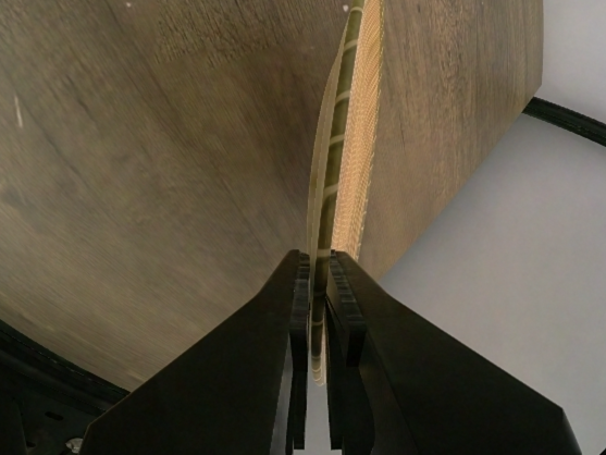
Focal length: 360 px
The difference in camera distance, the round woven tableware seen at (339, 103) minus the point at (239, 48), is -107 mm.
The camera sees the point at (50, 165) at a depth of 138 mm.
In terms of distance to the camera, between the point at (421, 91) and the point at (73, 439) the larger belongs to the point at (421, 91).
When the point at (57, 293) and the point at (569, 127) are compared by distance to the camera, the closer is the point at (57, 293).
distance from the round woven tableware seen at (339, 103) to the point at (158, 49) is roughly 126 mm
